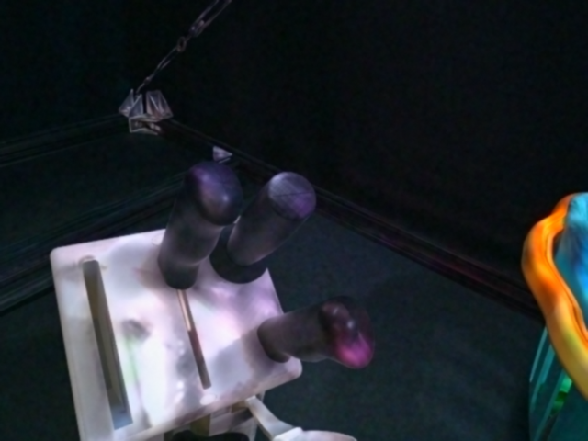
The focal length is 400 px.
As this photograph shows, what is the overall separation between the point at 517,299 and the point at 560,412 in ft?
0.51

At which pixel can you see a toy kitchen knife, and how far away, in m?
[192,238], 0.110 m

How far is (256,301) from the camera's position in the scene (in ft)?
0.49

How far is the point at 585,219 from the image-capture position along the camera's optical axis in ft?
0.71

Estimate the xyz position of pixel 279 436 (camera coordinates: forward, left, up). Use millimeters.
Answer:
(154, 5, -83)

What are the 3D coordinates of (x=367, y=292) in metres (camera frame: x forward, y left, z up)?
(0.335, -0.061, -0.060)

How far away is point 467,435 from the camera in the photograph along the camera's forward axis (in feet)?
0.80

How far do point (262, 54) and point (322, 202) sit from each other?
0.17 meters

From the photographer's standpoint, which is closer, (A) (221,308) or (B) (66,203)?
(A) (221,308)

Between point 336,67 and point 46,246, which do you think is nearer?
point 46,246

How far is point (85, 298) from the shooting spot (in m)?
0.13

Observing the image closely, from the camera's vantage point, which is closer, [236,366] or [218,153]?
[236,366]

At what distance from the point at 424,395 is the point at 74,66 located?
1.540ft

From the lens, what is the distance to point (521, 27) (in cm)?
28.4

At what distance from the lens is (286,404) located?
24.2 centimetres

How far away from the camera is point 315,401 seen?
247 millimetres

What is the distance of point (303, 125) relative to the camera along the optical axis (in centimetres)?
41.9

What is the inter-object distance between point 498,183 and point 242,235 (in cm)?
28.3
